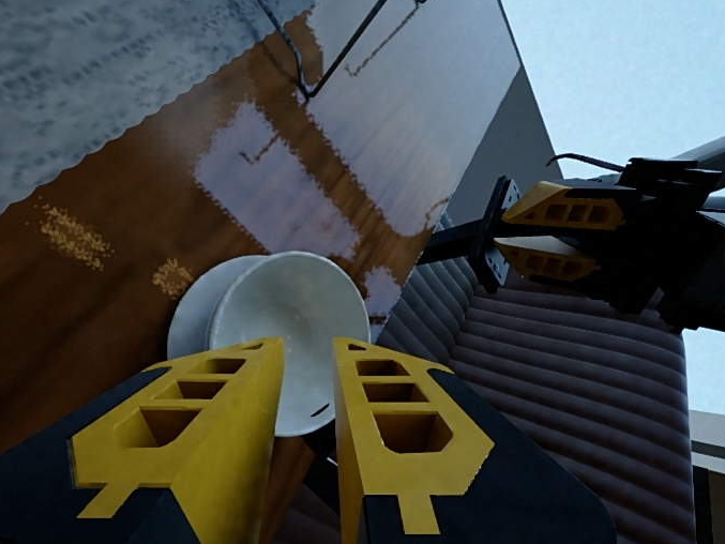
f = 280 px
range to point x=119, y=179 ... 7 inches.
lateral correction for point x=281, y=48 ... Left.
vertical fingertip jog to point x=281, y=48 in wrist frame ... 5 inches up.
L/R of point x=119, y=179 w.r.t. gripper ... Left.
